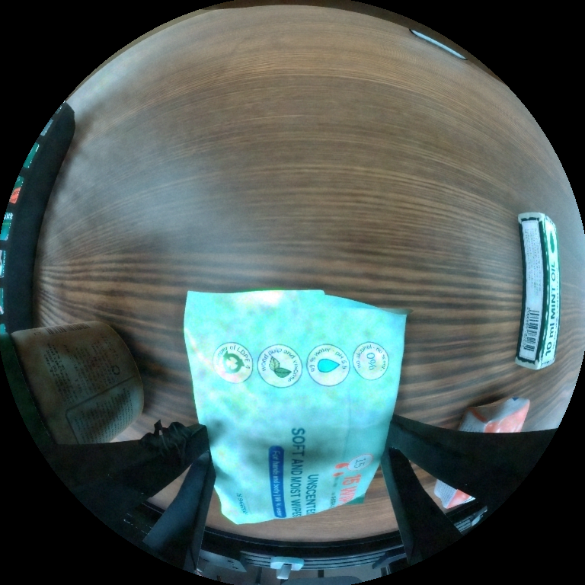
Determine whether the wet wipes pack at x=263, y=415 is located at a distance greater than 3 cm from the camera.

Yes.

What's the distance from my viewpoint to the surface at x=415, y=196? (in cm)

7.5 cm.

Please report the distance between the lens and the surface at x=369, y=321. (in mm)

66 mm.

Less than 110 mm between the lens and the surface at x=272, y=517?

Yes.

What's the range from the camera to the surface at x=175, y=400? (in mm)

83 mm.

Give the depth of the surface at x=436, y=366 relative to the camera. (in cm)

7.5 cm.

